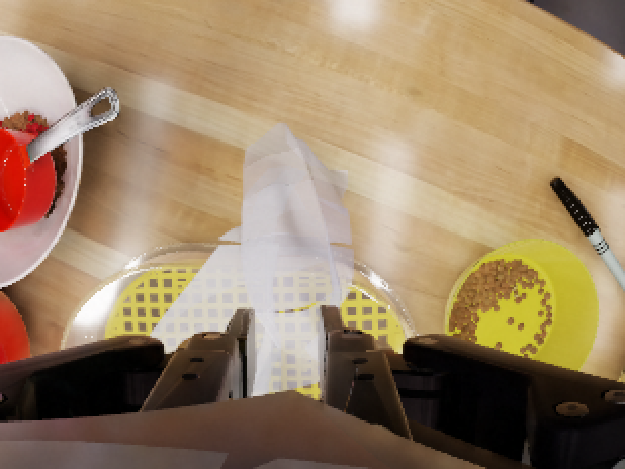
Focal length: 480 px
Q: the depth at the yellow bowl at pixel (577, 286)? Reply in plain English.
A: Somewhere near 313 millimetres.
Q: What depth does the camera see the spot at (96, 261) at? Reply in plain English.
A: Maybe 340 millimetres.
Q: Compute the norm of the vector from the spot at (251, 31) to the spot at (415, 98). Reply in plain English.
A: 133 millimetres or so.
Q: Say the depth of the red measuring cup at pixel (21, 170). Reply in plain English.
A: 307 millimetres or so.
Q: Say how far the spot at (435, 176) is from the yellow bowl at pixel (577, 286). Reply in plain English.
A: Looks like 135 millimetres.
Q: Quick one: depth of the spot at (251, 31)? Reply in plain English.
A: It's roughly 333 millimetres from the lens.
